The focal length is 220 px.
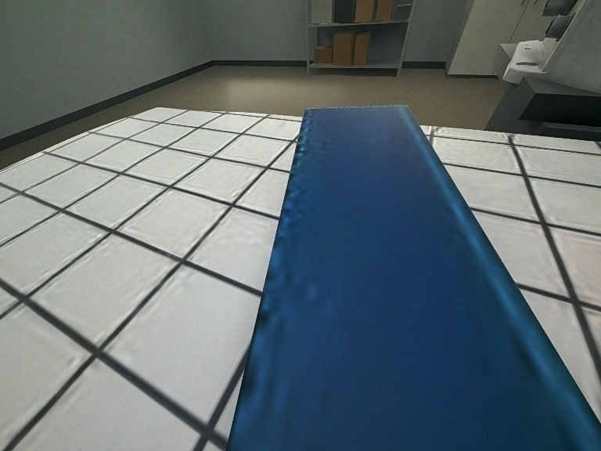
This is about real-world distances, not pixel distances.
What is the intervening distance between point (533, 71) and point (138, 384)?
1.061 feet

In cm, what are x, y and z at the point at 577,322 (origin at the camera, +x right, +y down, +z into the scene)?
(8.7, 3.0, 6.8)

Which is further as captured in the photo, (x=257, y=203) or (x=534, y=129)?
(x=534, y=129)

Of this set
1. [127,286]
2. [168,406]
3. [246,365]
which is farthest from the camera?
[127,286]

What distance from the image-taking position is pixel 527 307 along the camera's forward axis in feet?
0.134

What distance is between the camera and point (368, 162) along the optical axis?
0.078m

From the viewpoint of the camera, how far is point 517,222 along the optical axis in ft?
0.314

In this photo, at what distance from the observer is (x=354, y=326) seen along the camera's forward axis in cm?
4.0

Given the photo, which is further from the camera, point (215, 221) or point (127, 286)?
point (215, 221)

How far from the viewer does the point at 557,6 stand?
19.5 centimetres

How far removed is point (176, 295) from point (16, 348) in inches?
2.05

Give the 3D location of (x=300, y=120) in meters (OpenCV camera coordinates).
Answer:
(0.000, -0.093, 0.191)

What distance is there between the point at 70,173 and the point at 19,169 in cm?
4.8

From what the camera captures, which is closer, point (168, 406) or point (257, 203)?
point (168, 406)

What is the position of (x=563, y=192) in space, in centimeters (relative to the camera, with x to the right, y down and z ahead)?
(13.0, -1.6, 10.7)

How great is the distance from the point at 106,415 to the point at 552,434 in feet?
0.318

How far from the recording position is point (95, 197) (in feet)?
0.426

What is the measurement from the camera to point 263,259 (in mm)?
92

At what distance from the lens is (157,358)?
2.70 inches

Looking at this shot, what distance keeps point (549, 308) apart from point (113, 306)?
154 millimetres

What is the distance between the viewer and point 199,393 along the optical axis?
2.44 inches

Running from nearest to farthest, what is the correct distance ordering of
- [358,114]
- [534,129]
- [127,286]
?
1. [127,286]
2. [358,114]
3. [534,129]

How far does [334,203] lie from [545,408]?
0.173 ft
